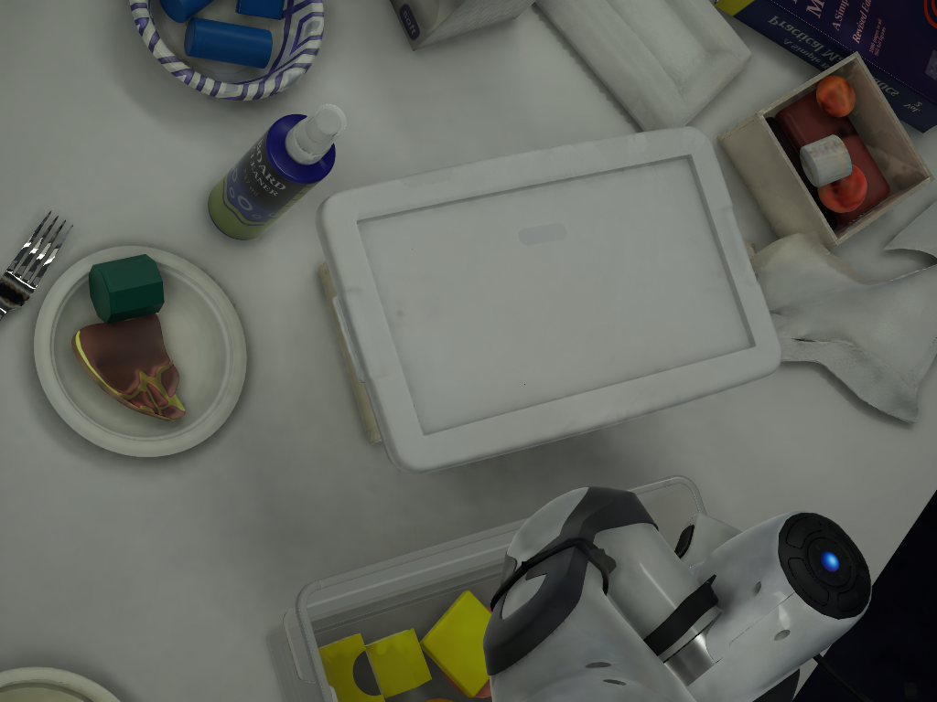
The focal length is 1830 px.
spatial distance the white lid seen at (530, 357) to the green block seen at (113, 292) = 29 cm
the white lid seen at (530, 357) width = 21 cm
